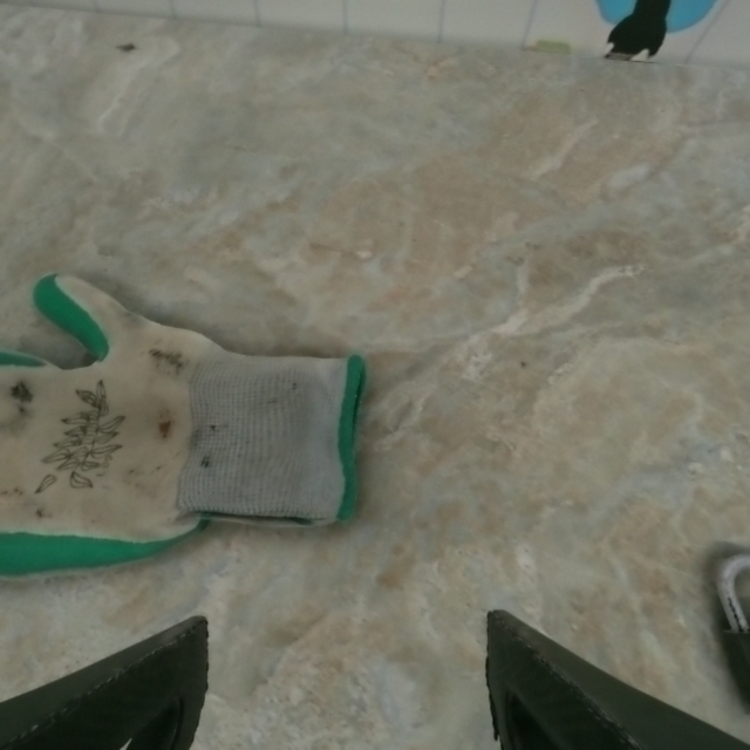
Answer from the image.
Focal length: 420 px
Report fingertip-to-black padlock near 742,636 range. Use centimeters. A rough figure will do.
15 cm
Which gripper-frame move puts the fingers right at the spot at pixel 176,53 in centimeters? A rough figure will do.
14 cm to the left, 27 cm up, 25 cm forward
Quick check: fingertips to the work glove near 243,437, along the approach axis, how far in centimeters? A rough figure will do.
8 cm
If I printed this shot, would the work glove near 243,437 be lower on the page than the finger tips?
No
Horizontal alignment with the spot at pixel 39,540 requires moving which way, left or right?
Left
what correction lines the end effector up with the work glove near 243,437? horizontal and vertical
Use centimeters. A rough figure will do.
5 cm to the left, 2 cm up
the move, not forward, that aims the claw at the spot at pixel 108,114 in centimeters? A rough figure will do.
17 cm to the left, 21 cm up
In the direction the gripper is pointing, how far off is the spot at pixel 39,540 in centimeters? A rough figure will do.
7 cm
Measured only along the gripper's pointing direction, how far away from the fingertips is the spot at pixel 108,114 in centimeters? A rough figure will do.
21 cm
